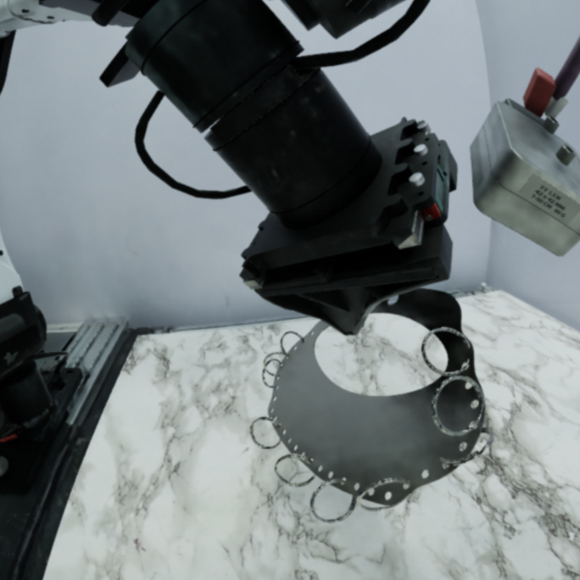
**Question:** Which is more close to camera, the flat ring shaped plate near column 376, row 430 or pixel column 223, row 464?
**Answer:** the flat ring shaped plate near column 376, row 430

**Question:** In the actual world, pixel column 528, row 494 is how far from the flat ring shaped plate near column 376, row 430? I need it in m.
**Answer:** 0.204 m

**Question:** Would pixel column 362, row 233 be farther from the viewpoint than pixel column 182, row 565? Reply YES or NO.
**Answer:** NO

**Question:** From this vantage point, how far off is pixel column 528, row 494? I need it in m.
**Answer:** 0.201 m

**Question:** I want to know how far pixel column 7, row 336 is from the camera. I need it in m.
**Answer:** 0.223 m

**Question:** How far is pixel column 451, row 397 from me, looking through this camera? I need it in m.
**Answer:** 0.127 m

